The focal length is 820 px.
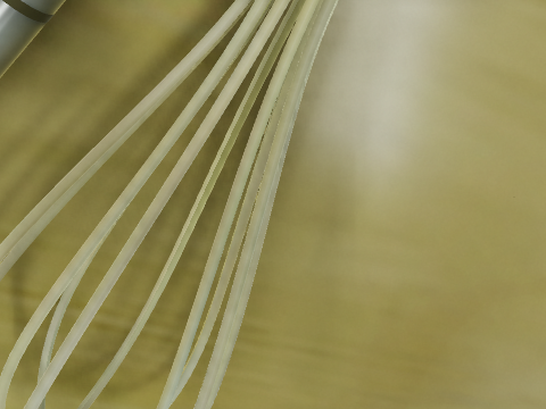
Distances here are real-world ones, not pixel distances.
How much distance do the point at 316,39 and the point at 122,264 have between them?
0.056m

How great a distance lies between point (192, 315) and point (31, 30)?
2.57 inches

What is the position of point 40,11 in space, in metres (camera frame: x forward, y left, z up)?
(0.164, 0.046, 0.038)

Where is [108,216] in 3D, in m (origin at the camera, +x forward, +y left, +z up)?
(0.164, 0.032, -0.002)

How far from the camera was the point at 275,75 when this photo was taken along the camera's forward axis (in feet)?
0.511

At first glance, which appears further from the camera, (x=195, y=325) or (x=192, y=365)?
(x=192, y=365)

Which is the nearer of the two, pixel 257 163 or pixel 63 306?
pixel 257 163

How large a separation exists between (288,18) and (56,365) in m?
0.082

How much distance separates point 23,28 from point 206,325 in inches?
3.22

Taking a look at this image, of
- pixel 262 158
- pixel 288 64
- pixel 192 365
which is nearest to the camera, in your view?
pixel 288 64

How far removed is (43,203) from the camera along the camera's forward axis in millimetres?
166

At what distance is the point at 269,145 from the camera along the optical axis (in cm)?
17.7

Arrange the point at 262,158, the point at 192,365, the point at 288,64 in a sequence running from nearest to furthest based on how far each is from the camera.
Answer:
the point at 288,64
the point at 262,158
the point at 192,365

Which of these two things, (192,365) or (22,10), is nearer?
(22,10)

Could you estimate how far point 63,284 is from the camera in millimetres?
167

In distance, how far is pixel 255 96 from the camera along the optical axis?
0.175 m

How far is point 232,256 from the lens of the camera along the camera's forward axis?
19.2cm

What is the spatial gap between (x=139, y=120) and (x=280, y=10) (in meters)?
0.038

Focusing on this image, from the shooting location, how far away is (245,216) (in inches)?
7.33

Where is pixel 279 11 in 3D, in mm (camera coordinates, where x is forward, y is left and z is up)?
(152, -1, 36)

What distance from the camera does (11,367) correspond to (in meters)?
0.172

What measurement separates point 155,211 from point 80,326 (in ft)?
0.086

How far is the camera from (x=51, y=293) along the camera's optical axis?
0.167 meters
